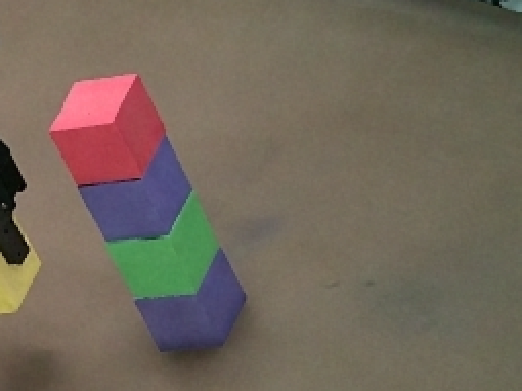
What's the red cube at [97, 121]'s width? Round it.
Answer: 0.1 meters
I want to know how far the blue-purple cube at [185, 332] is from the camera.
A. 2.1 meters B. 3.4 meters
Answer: B.
